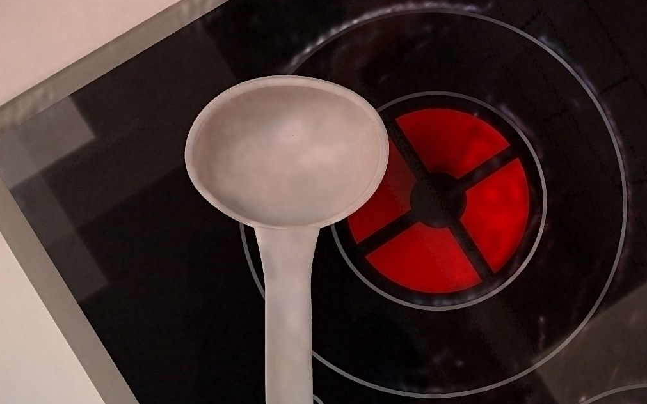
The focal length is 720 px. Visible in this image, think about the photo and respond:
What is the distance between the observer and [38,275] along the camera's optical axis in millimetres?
190

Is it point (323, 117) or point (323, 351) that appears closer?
point (323, 117)

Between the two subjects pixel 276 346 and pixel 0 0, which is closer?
pixel 276 346

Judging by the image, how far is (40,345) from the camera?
193 millimetres

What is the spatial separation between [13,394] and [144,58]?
0.096 m

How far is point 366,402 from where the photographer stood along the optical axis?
0.633ft

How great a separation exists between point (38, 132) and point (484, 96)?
4.79 inches

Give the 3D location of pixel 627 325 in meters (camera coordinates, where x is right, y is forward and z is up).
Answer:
(0.084, 0.199, -0.034)

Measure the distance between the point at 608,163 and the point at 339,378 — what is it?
0.096 metres

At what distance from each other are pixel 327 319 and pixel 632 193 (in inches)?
3.63

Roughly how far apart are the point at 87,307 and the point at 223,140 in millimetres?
73

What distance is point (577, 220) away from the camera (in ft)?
0.658

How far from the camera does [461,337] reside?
0.196m

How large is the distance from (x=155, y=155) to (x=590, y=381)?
133 mm

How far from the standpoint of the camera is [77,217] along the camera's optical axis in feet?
0.629

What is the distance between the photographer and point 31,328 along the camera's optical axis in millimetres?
193

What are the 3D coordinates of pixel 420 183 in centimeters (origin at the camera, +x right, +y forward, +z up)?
(2.7, 19.8, 0.5)

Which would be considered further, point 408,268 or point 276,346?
point 408,268

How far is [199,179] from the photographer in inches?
5.56

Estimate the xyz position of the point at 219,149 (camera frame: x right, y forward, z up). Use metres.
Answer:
(-0.021, 0.147, 0.011)

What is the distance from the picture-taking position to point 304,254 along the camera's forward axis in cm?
14.8
